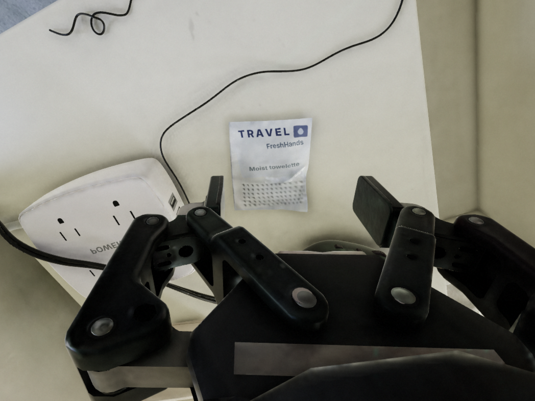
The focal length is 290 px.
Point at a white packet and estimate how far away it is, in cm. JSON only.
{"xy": [283, 165], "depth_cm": 22.0}
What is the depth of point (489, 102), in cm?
35.6
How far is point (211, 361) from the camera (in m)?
0.064
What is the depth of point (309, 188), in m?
0.235
